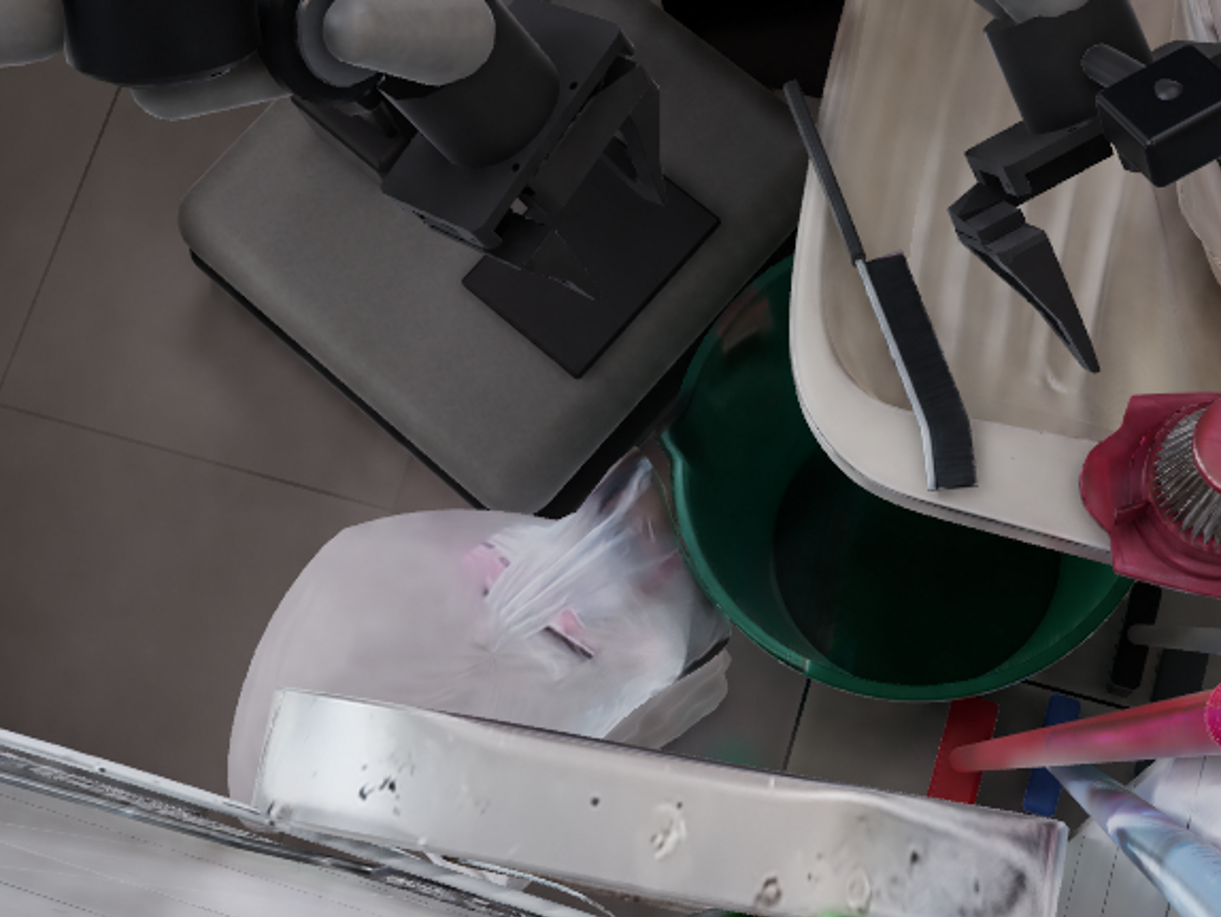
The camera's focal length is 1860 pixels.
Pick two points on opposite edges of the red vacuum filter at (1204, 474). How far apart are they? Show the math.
Real size ≈ 9.9 cm
Endpoints: (1188, 593), (1217, 391)
Size in pixels = √((1217 − 1188)² + (593 − 391)²) = 204 px
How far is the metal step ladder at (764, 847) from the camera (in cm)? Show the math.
Real size ≈ 27.8 cm
Endpoints: (260, 757), (1056, 899)
Size in pixels = √((1056 − 260)² + (899 − 757)²) = 809 px
Distance = focal length × real size / size in pixels = 1860 × 27.8 / 809 = 63.9 cm
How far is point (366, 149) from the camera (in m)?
1.667
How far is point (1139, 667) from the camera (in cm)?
168.3
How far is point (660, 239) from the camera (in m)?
1.701
